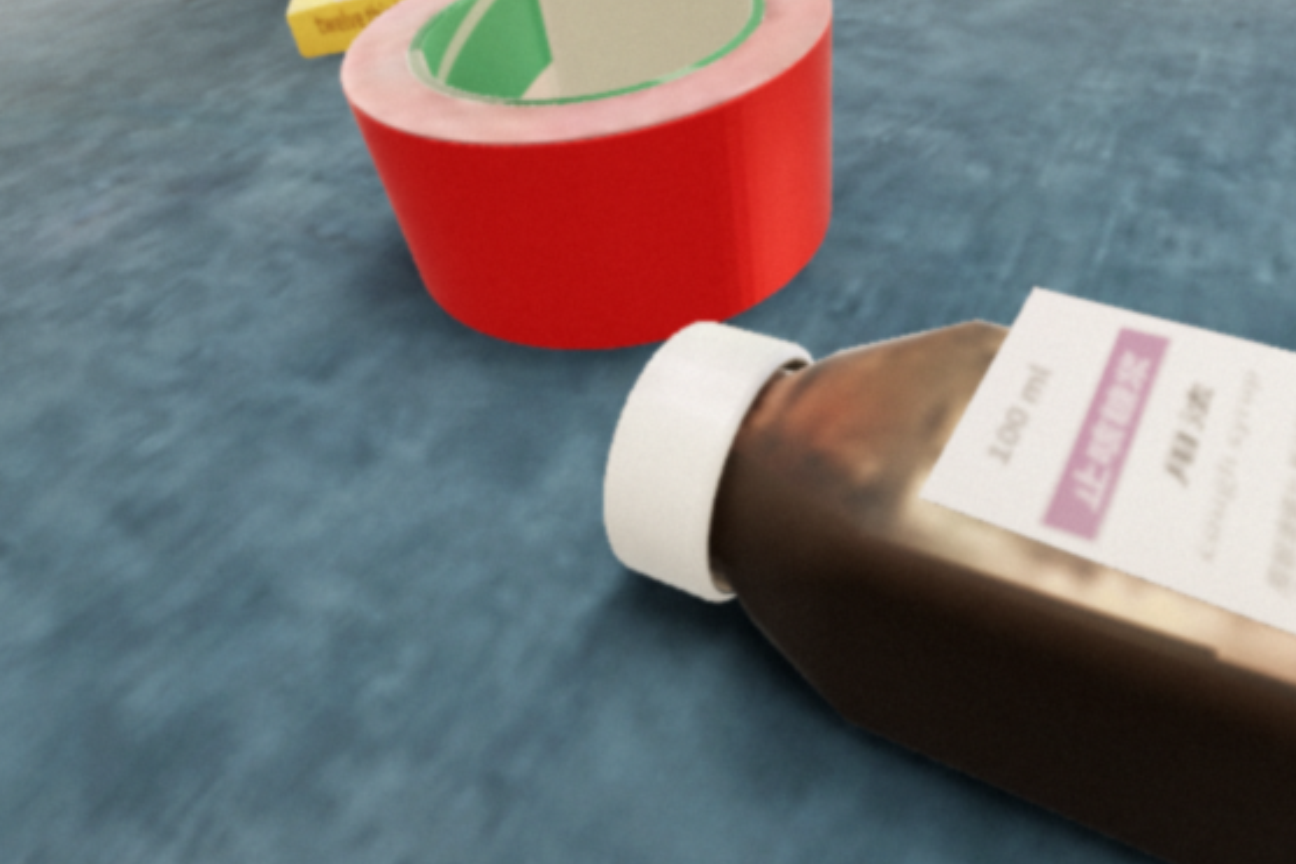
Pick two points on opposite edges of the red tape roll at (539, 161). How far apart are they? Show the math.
Actual size: about 9.0 cm
Edges: (382, 180), (831, 106)
Size in pixels = sqrt((831 - 382)^2 + (180 - 106)^2) = 455 px
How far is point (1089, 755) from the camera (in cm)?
9.4
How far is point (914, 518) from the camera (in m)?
0.090
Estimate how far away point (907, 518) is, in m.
0.090
